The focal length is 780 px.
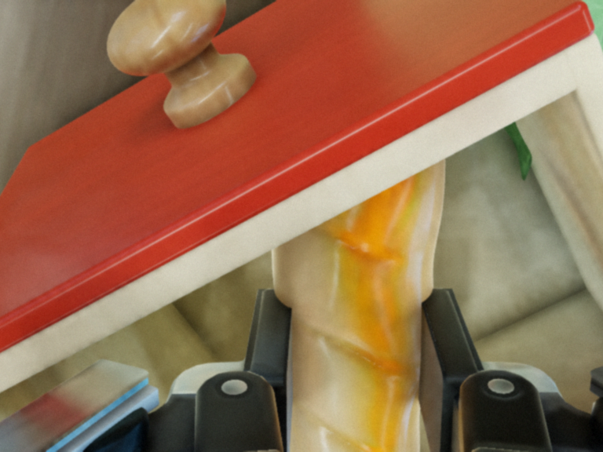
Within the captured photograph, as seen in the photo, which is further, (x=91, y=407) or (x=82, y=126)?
(x=82, y=126)

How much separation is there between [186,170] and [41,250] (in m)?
0.029

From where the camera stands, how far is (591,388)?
0.376 ft

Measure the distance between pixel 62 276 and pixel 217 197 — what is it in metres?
0.027

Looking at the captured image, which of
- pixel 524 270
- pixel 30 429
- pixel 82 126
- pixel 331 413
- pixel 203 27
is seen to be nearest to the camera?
pixel 30 429

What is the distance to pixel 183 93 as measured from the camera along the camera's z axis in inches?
5.43

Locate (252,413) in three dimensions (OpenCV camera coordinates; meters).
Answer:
(-0.007, 0.027, 0.111)

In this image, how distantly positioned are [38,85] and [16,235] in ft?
0.223

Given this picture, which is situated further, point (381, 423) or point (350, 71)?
point (381, 423)

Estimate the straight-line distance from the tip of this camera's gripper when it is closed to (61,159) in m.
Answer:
0.072

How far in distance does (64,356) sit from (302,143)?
0.161ft

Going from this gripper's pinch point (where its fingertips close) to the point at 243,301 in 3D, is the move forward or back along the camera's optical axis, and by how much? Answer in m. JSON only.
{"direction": "forward", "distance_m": 0.052}

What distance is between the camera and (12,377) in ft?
0.394

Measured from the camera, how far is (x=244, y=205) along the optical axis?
10.8 centimetres

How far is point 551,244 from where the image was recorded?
21.3 centimetres

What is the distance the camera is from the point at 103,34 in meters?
0.192

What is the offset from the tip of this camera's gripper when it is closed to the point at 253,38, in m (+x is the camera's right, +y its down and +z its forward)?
(-0.021, -0.061, 0.001)

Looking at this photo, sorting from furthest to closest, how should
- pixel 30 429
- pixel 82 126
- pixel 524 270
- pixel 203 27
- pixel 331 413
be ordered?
1. pixel 524 270
2. pixel 82 126
3. pixel 331 413
4. pixel 203 27
5. pixel 30 429

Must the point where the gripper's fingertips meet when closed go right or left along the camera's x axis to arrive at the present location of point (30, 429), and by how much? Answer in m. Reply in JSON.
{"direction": "left", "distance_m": 0.046}

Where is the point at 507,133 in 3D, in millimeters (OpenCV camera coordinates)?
(52, -23, 196)

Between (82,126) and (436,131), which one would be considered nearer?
(436,131)

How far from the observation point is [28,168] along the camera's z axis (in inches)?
6.98

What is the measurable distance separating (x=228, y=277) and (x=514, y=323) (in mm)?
85

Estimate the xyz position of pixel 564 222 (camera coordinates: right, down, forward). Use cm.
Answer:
(6.6, -0.1, 19.3)

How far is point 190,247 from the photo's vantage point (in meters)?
0.111

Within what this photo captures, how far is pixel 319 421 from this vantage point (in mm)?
155

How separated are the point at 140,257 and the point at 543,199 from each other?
13.0 centimetres
